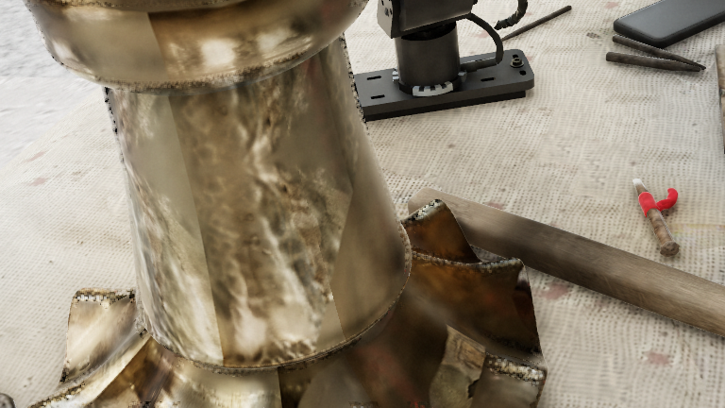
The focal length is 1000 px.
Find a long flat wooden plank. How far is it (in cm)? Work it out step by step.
Location: (675, 287)
Edge pixels: (562, 280), (578, 234)
Span in pixels = √((578 - 562)² + (280 - 234)²) = 49 px
Actual span ≈ 3.7 cm
Distance from the camera = focal length · actual span / span in pixels = 1000 · 3.7 / 49 = 75.5 cm
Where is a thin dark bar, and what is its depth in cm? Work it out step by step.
Location: (613, 58)
Edge pixels: (606, 56), (701, 69)
Span in pixels = √((701 - 606)² + (69 - 56)²) = 96 px
Actual span ≈ 9.4 cm
Distance from the camera = focal length · actual span / span in pixels = 1000 · 9.4 / 96 = 97.9 cm
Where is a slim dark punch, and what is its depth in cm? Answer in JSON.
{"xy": [632, 43], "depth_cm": 103.4}
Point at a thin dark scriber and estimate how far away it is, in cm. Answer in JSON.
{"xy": [565, 9], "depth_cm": 112.4}
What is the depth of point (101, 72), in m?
0.492
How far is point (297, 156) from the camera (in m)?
0.547
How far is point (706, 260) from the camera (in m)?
0.760
